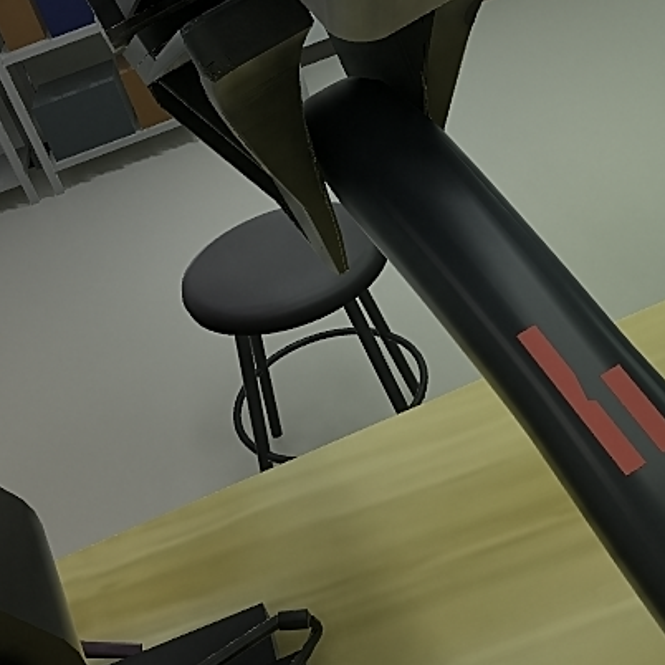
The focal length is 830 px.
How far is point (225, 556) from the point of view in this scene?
40.9 centimetres

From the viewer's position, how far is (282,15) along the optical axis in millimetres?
139

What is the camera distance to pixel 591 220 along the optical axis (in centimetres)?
193.7

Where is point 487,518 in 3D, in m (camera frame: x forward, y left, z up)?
(0.387, -0.069, -0.083)

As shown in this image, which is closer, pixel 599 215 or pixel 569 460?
pixel 569 460

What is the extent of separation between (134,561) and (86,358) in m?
1.706

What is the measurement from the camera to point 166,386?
1860 millimetres

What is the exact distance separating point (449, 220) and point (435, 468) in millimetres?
253

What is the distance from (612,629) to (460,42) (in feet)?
0.775

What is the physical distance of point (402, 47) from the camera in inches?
7.97

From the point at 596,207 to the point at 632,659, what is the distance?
1.781 meters

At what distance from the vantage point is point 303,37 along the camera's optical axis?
14.7 centimetres

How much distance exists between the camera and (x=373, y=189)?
0.637 ft

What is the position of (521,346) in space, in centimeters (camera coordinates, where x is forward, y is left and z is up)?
(17.0, -3.8, -0.3)

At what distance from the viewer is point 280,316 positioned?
112.3 cm

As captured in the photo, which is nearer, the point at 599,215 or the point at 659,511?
the point at 659,511
